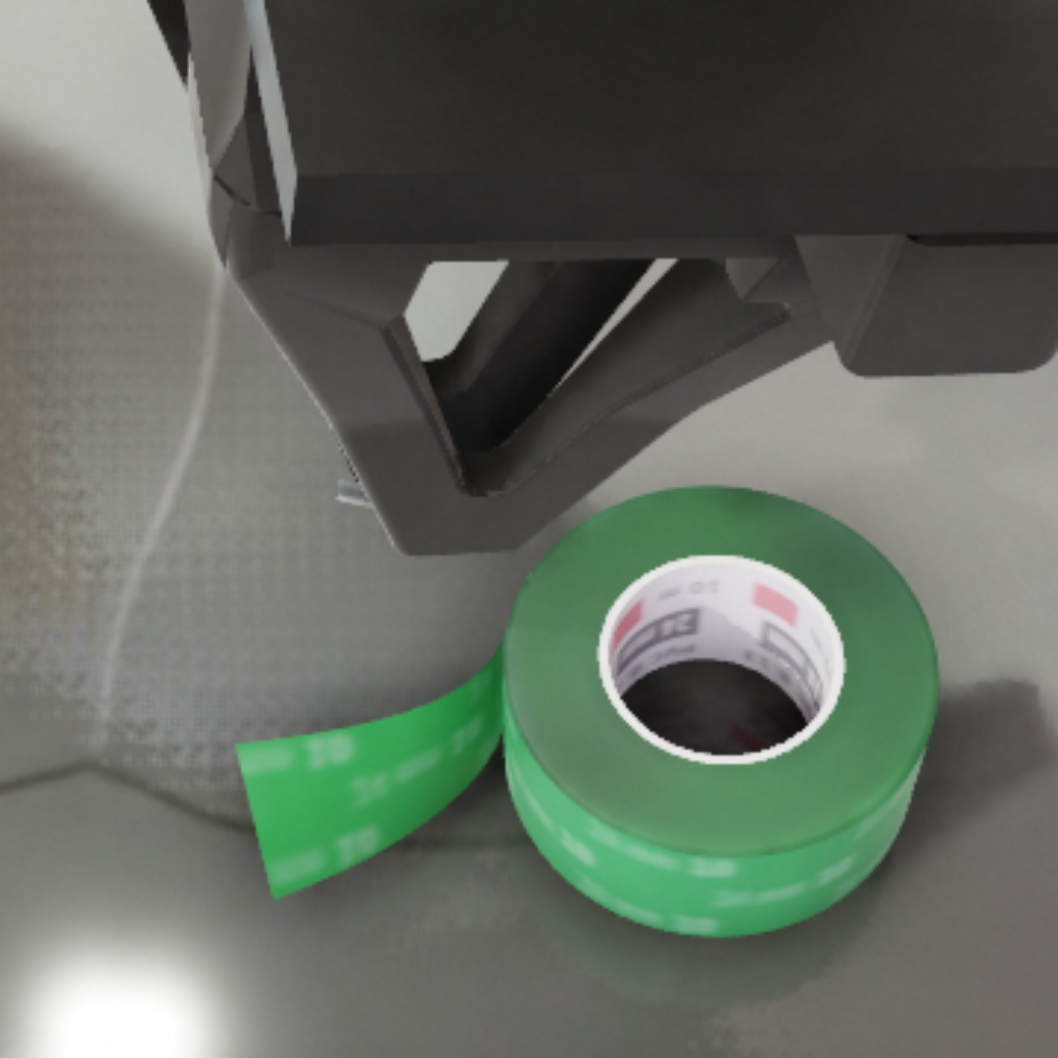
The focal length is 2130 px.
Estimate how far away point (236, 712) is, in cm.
28.5
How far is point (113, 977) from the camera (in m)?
0.263
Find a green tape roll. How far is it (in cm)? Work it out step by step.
Pixel: (630, 806)
Opposite edges: (572, 884), (606, 509)
Size in pixels = sqrt((606 - 572)^2 + (884 - 509)^2) = 377 px
Actual size ≈ 4.8 cm
Depth = focal length * actual size / size in pixels = 2130 * 4.8 / 377 = 27.1 cm
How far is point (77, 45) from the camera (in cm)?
35.9
